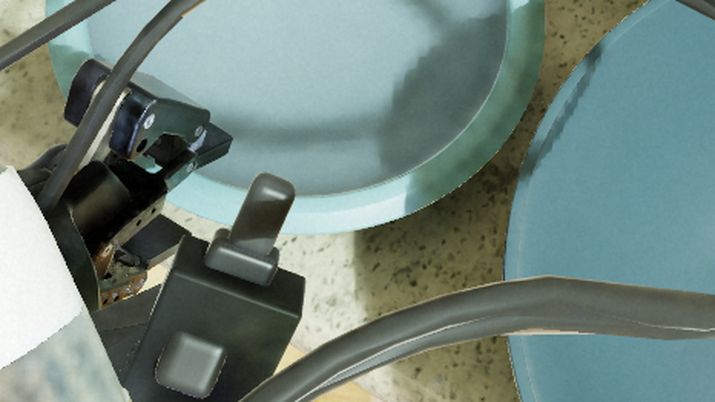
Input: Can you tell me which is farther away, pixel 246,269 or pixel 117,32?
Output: pixel 117,32
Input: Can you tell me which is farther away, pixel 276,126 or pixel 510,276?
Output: pixel 276,126
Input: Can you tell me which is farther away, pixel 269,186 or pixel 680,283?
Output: pixel 680,283
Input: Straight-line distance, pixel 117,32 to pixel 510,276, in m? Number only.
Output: 0.234
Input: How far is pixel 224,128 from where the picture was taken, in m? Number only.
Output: 0.505
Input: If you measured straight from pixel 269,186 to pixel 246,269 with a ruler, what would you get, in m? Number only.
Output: 0.022
